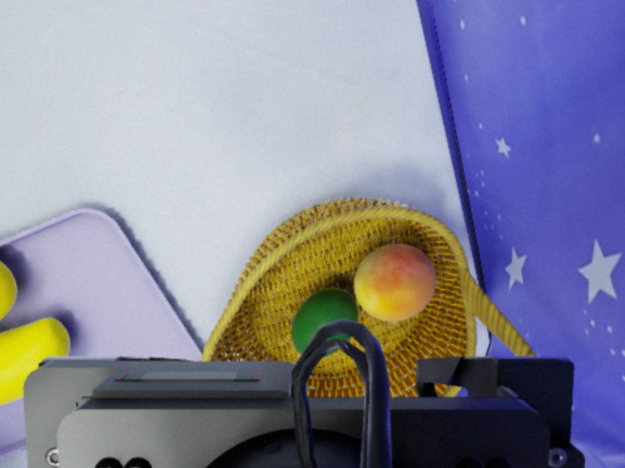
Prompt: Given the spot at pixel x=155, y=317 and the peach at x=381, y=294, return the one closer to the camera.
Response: peach at x=381, y=294

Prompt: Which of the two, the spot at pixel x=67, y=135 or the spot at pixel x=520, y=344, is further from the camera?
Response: spot at pixel x=67, y=135

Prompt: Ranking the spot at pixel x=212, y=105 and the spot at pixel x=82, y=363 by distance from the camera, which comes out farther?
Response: spot at pixel x=212, y=105

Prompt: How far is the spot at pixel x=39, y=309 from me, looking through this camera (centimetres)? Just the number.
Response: 41.0

